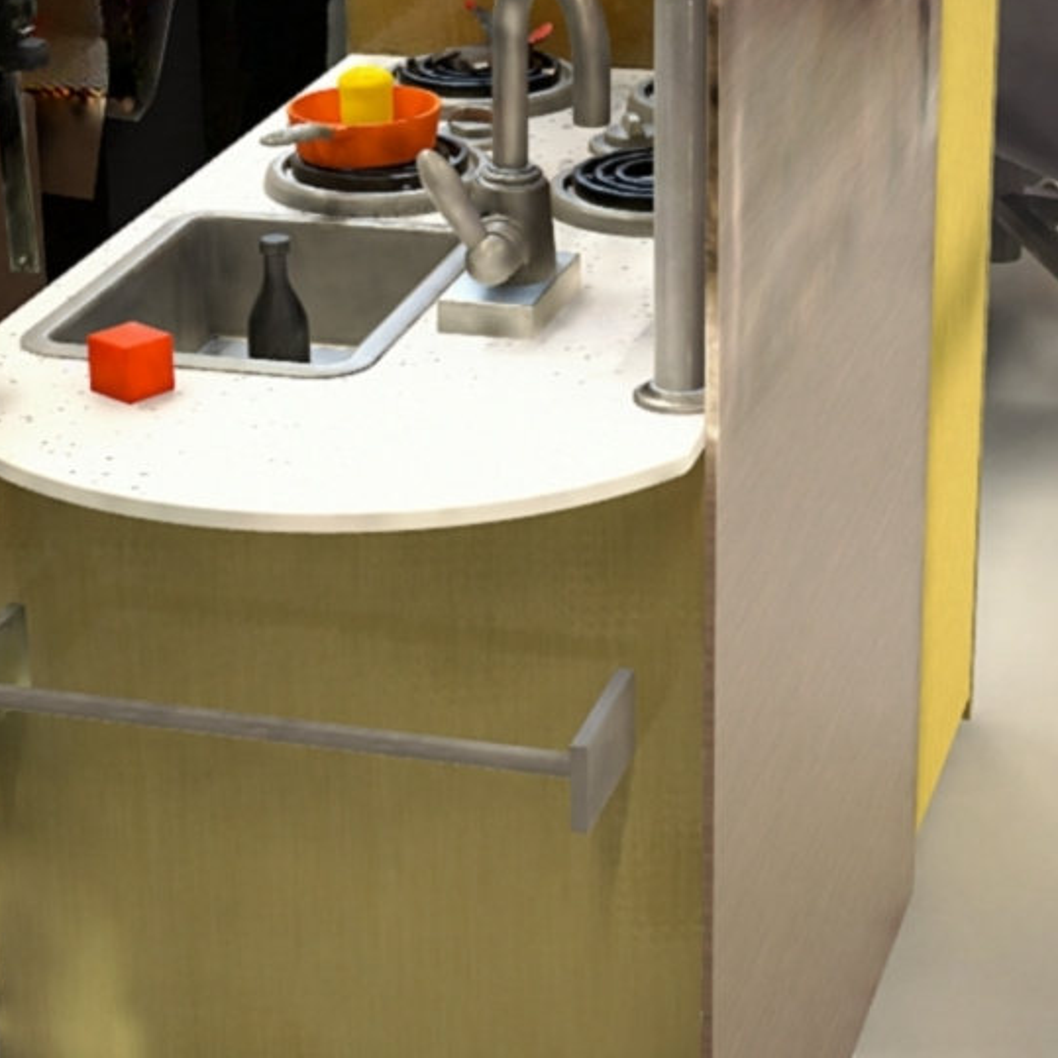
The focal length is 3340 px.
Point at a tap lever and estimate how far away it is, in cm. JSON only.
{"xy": [487, 267], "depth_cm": 163.9}
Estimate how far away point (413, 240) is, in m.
1.832
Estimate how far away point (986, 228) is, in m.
2.385
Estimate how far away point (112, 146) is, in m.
3.141
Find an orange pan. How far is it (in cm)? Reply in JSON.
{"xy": [317, 144], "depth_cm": 188.4}
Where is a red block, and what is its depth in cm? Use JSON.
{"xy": [134, 356], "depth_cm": 158.3}
